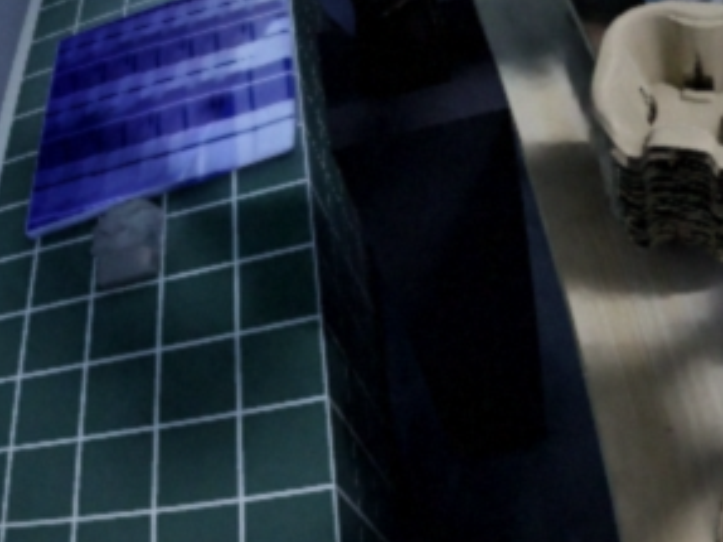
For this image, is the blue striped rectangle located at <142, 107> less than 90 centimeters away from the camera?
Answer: No
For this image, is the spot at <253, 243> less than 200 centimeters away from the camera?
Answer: Yes
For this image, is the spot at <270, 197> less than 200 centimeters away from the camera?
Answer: Yes
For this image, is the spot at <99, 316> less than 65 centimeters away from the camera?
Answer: No
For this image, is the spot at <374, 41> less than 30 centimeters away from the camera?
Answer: No
